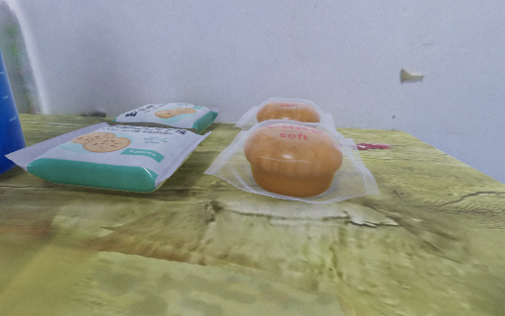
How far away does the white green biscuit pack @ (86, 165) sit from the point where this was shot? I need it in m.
Measured from the camera, the white green biscuit pack @ (86, 165) is 0.158 m away.

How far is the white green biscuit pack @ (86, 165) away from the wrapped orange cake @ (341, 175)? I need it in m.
The distance separating the white green biscuit pack @ (86, 165) and the wrapped orange cake @ (341, 175) is roughly 0.145 m.

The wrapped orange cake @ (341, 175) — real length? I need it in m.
The maximum extent of the wrapped orange cake @ (341, 175) is roughly 0.092 m.

